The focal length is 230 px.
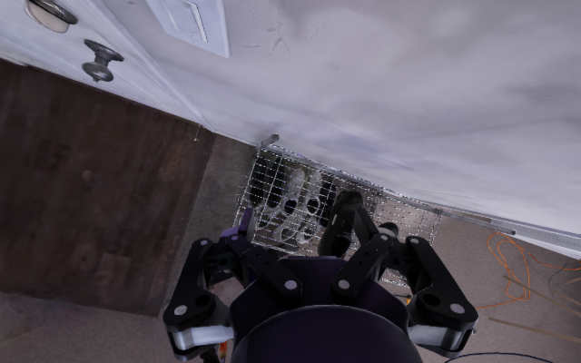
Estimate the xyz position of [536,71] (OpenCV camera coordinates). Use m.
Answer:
(0.175, -0.078, 0.164)

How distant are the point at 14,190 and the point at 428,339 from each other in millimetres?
1923

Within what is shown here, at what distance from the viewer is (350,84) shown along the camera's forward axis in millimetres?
274

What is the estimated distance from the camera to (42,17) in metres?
0.340

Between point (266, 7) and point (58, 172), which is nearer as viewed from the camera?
point (266, 7)

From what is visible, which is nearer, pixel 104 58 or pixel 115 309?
pixel 104 58

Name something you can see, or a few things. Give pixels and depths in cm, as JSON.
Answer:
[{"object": "white light switch rocker", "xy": [182, 10], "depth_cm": 20.8}, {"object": "wire shoe rack", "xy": [495, 228], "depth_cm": 85.7}]

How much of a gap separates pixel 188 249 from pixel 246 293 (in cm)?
151.5

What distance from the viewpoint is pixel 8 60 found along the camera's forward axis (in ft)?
3.885

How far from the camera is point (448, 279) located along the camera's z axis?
0.392 feet

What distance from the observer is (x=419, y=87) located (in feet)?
0.765

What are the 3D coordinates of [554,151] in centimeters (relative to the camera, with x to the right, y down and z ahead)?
(31.0, -3.6, 27.2)

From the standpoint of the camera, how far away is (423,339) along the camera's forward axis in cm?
10.8

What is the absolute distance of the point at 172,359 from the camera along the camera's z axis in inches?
58.50

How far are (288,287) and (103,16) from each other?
373 mm

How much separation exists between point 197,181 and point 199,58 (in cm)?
119.1

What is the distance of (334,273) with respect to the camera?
0.412ft

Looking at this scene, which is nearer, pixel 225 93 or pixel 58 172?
pixel 225 93
